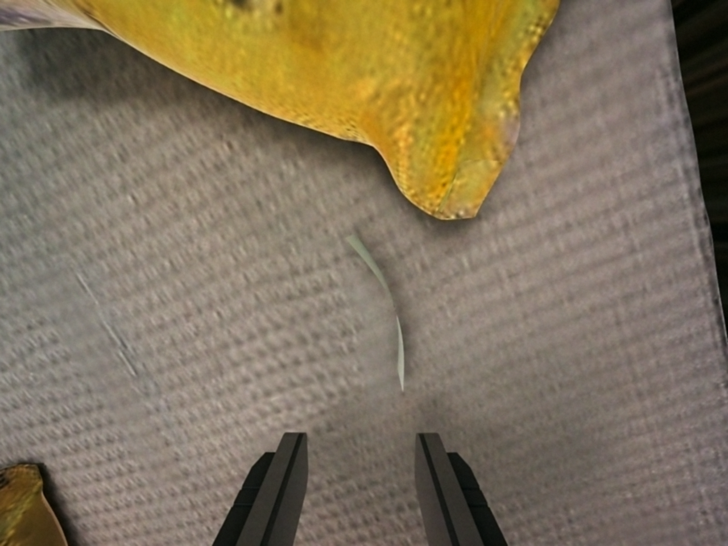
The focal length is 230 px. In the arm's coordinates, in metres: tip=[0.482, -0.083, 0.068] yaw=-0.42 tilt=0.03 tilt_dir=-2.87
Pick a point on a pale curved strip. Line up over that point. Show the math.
Pale curved strip: at (366, 254)
Going straight down, the gripper lands at: (364, 375)
Gap right in the picture: about 0.001 m
Gap up in the picture: about 0.066 m
Picture right, in the arm's axes = (cos(yaw), sin(yaw)) = (cos(-0.42), sin(-0.42)) = (0.913, -0.408)
Picture up, in the arm's axes = (-sin(yaw), cos(yaw)) = (0.408, 0.913)
Move = gap right * picture right + gap up * picture up = 0.001 * (0.913, -0.408) + 0.066 * (0.408, 0.913) = (0.028, 0.060) m
Target = tip + move = (0.482, -0.083) + (0.028, 0.060) = (0.510, -0.023) m
Distance to move = sqrt(0.028^2 + 0.060^2) = 0.066 m
Lined up before moving (within 0.02 m)? 0.066 >= 0.02, so no
